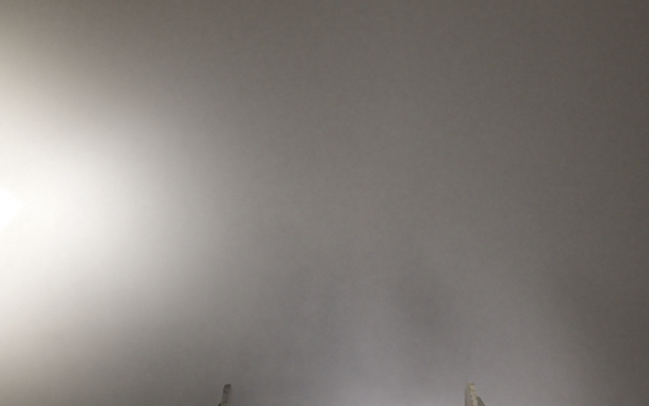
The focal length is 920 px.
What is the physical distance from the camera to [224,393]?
4.61 inches

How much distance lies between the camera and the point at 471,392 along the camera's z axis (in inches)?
4.60

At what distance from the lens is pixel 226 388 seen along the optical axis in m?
0.12

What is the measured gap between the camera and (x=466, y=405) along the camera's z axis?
0.395 feet

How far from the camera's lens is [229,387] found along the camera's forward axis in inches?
4.67
